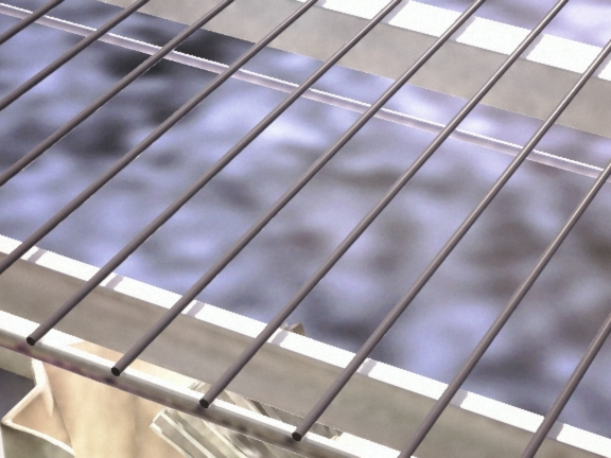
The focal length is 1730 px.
I'd like to know which is nearer the camera: the surface at [224, 385] or the surface at [365, 117].
The surface at [224, 385]

Which one's further back, the surface at [334, 31] or the surface at [519, 157]?
The surface at [334, 31]

Camera distance of the surface at [556, 109]?
0.536 m

Not the pixel distance, the real one: how far is the surface at [224, 385] from the surface at [519, 157]?
0.136 m

What is the distance between the camera and the surface at [151, 2]?
0.635 m

What depth would a depth sensor at the camera report for the surface at [366, 60]?
0.603 m

I'd like to know the distance between the surface at [365, 117] and the surface at [151, 2].
0.138 m

